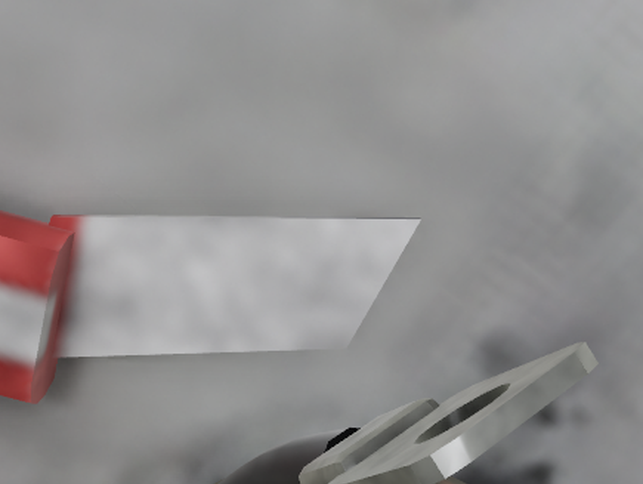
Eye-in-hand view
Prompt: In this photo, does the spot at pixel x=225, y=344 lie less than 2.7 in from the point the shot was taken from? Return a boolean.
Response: False

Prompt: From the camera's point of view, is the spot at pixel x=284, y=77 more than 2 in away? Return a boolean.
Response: True

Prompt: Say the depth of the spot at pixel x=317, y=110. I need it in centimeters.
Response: It's 11.0 cm away.

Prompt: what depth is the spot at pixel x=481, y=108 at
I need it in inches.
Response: 4.3 in or so.

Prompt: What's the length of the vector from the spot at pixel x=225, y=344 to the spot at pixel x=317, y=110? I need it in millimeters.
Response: It's about 28 mm.

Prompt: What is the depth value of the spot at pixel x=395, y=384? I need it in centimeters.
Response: It's roughly 11.5 cm from the lens.

